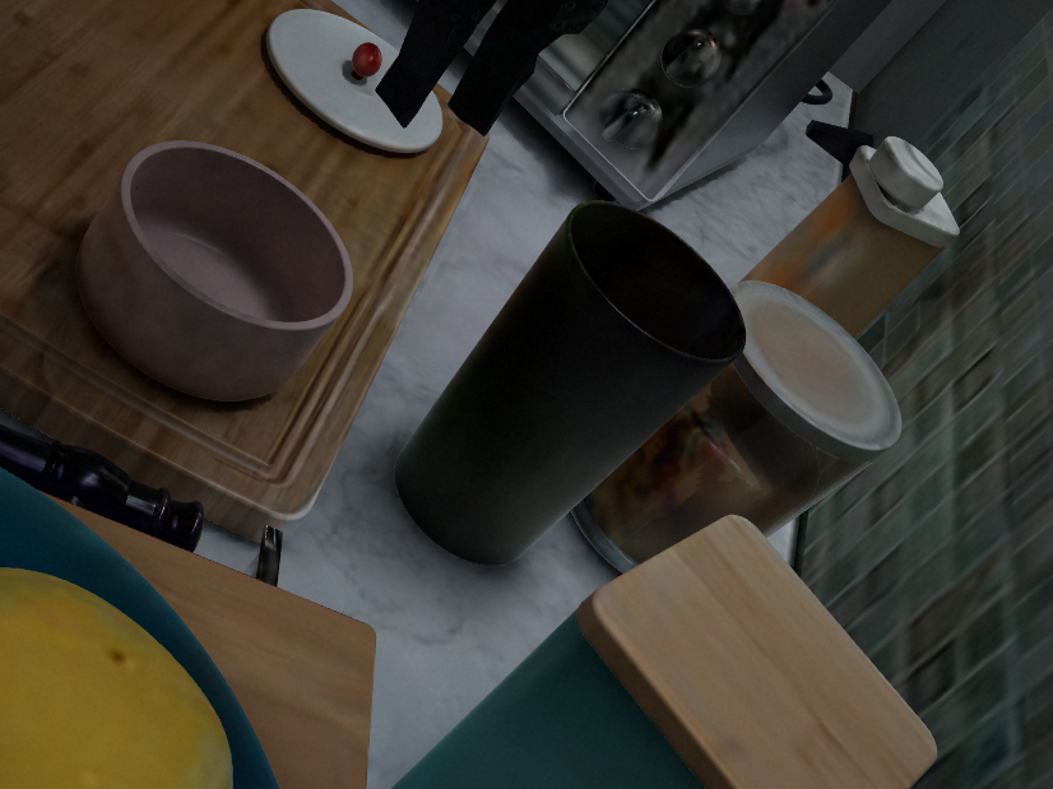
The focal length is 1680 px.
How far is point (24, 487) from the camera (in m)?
0.436
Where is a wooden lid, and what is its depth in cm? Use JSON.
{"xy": [700, 660], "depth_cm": 57.7}
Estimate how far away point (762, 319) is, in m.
0.799
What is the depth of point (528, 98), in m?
1.075
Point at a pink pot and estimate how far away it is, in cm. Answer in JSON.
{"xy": [188, 292], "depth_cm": 66.7}
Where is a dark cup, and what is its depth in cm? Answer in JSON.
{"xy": [527, 422], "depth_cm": 71.4}
